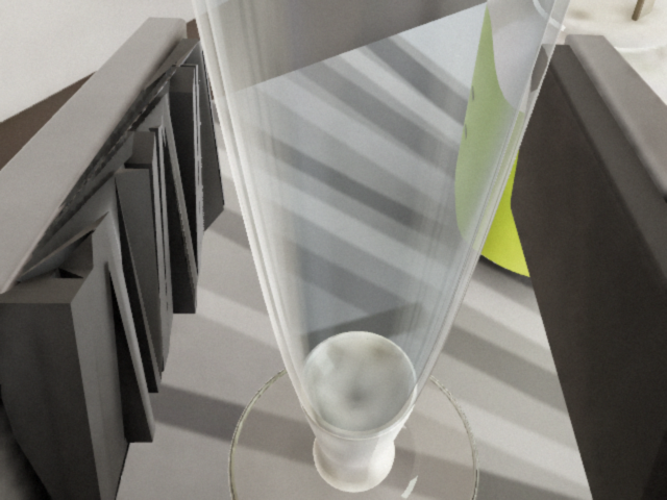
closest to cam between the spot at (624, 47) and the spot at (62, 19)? The spot at (624, 47).
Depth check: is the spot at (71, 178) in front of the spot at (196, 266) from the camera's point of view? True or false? True.
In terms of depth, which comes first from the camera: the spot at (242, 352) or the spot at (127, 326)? The spot at (127, 326).
